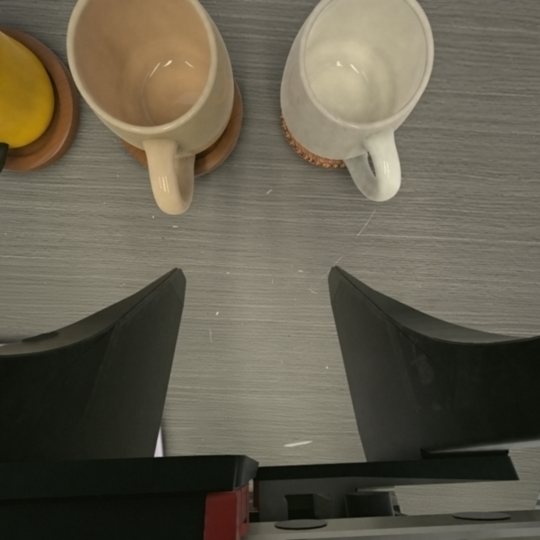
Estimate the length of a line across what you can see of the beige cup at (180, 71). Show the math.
True size ≈ 8.6 cm
Endpoints: (104, 124), (223, 42)
Apparent size = √((223 − 104)² + (124 − 42)²) = 145 px
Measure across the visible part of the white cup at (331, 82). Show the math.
True size ≈ 8.4 cm
Endpoints: (284, 70), (414, 105)
Apparent size = √((414 − 284)² + (105 − 70)²) = 135 px
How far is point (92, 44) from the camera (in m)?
0.198
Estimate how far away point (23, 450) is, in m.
0.054
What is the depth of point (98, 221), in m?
0.285
